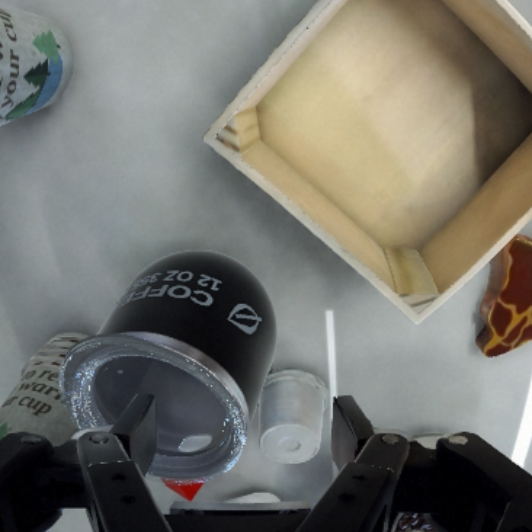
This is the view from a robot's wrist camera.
1. Q: in the end effector's frame, how should the end effector translate to align with the black tumbler seen at (218, 317)?
left by 12 mm, then up by 32 mm
2. How far ahead of the fingertips, along the approach axis, is the black tumbler seen at (218, 317)?
33 mm
3. Is the target, the small white pod cup seen at (289, 399), left or right of where the fingers are?
right
4. What two moves in the plane perpendicular to the gripper's axis would put the TCP in line with the wooden box seen at (439, 101)?
right by 102 mm, then up by 138 mm
5. Along the gripper's pointing direction, would the wooden box seen at (439, 101) lie beyond a 100 mm advance?
no
6. What is the projected distance from the fingertips to the small white pod cup seen at (289, 399) along the approach direction?
109 mm
